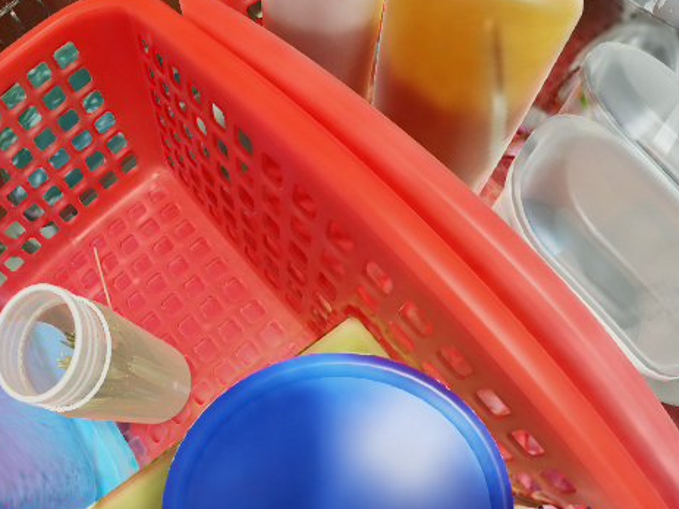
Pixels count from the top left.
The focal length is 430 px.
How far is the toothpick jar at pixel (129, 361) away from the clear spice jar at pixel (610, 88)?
207 mm
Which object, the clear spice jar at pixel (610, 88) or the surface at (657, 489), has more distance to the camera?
The clear spice jar at pixel (610, 88)
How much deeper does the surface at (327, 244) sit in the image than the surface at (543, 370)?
39 mm
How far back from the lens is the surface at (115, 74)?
178 mm
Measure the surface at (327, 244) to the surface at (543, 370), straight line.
71 mm
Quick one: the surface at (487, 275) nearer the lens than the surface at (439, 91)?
Yes
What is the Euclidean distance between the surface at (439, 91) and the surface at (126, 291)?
178 mm
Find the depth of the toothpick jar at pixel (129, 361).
122 mm
